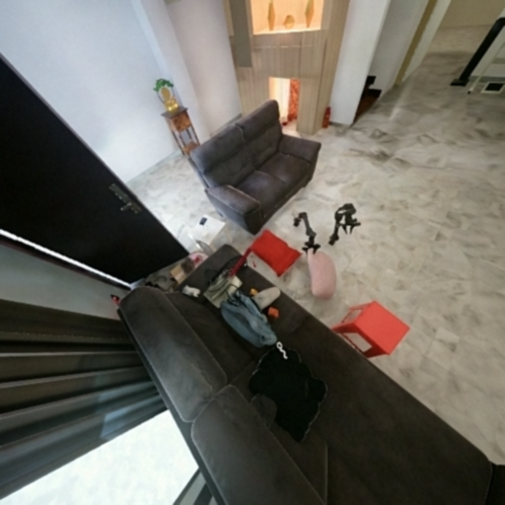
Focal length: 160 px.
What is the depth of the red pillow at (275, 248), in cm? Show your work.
Actual size ~ 34.8 cm
Opposite edges: (264, 261), (283, 241)
Apparent size = sqrt((283 - 264)**2 + (261 - 241)**2) = 28 px
Depth = focal length * actual size / apparent size = 160 * 34.8 / 28 = 198.9 cm
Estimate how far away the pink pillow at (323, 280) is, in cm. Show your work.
Actual size ~ 46.5 cm
Opposite edges: (319, 251), (326, 299)
Apparent size = sqrt((326 - 319)**2 + (299 - 251)**2) = 49 px
Depth = focal length * actual size / apparent size = 160 * 46.5 / 49 = 151.8 cm
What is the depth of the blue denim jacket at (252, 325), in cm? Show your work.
Actual size ~ 34.2 cm
Opposite edges: (234, 301), (266, 344)
Apparent size = sqrt((266 - 234)**2 + (344 - 301)**2) = 54 px
Depth = focal length * actual size / apparent size = 160 * 34.2 / 54 = 101.3 cm
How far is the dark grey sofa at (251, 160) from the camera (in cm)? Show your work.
Actual size ~ 115.6 cm
Opposite edges: (222, 130), (289, 199)
Apparent size = sqrt((289 - 222)**2 + (199 - 130)**2) = 96 px
Depth = focal length * actual size / apparent size = 160 * 115.6 / 96 = 192.7 cm
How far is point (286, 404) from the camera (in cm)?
86.1
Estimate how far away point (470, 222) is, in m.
1.849
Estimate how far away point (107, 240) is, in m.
1.539
